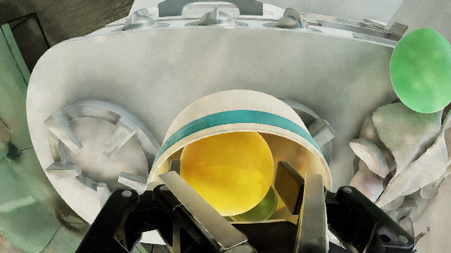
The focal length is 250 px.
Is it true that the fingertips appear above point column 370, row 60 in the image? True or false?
false

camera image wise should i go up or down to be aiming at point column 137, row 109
up

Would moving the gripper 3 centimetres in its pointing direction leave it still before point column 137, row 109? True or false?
true

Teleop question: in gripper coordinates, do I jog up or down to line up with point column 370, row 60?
up

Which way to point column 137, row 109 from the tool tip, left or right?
left

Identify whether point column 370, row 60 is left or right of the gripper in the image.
right

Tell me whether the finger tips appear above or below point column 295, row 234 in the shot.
above

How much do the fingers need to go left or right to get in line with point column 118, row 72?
left: 9 centimetres

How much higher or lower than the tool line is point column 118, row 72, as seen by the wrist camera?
up: 7 centimetres

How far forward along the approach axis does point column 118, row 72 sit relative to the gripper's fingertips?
5 centimetres

